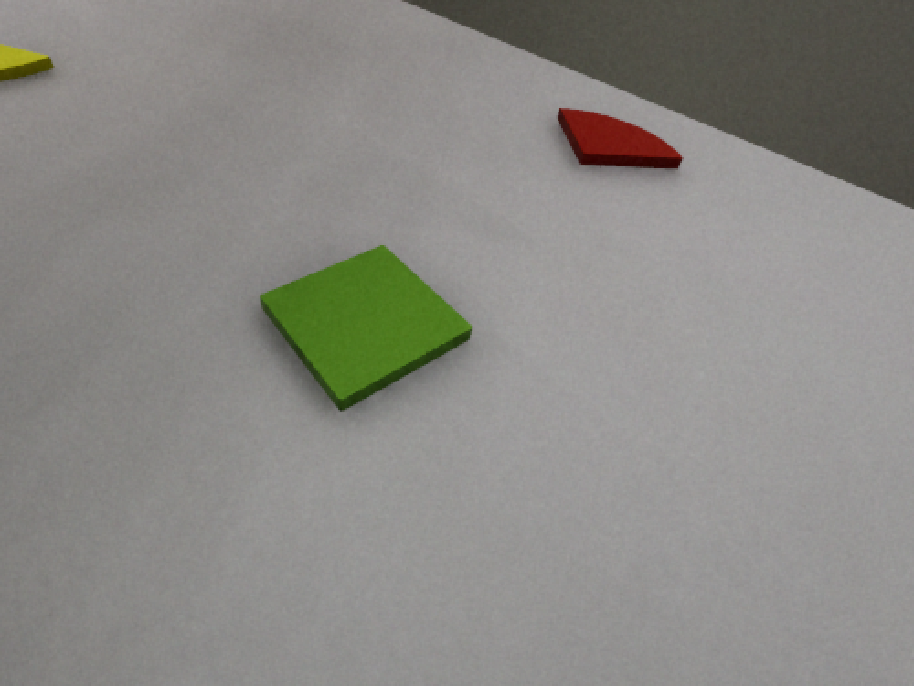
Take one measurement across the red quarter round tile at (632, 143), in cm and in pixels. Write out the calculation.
True size ≈ 2.7 cm
Opposite edges: (564, 134), (676, 150)
Apparent size = √((676 − 564)² + (150 − 134)²) = 113 px
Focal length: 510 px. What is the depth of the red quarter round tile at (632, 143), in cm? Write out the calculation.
Depth = focal length × true size ÷ apparent size = 510 × 2.7 ÷ 113 = 12.2 cm
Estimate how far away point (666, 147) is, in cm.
12.6
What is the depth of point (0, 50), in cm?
14.1
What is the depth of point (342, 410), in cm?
7.1
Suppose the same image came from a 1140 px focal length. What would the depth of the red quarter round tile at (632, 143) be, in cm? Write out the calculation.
Depth = focal length × true size ÷ apparent size = 1140 × 2.7 ÷ 113 = 27.2 cm
